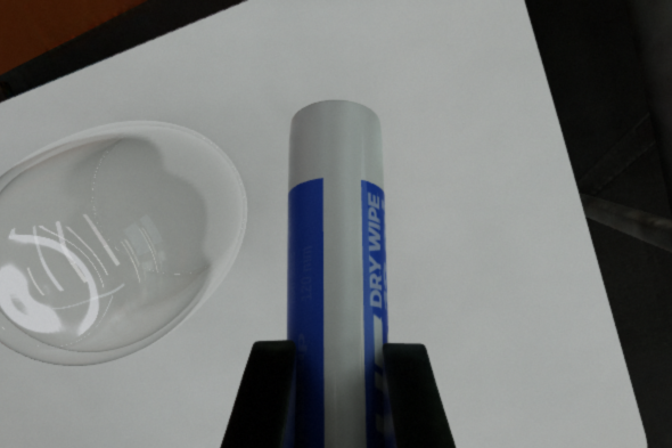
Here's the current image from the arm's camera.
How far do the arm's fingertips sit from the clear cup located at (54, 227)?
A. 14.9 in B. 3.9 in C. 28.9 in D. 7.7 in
B
